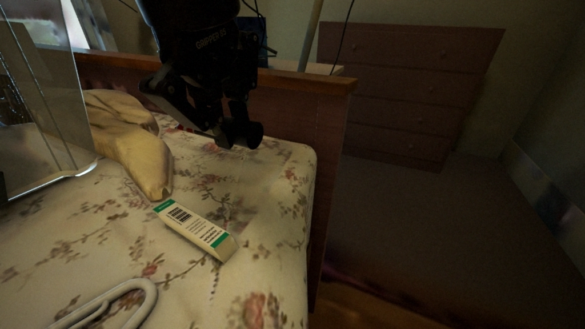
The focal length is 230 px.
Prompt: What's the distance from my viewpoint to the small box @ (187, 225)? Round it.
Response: about 25 centimetres

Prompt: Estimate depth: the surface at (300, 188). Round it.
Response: about 38 centimetres

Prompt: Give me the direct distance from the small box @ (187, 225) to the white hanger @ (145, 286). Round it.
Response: about 6 centimetres

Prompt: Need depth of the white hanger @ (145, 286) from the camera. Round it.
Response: about 22 centimetres

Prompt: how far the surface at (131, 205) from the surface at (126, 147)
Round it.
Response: about 11 centimetres

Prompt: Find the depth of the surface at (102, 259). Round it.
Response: about 25 centimetres

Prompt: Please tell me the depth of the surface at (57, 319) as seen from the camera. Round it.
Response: about 20 centimetres

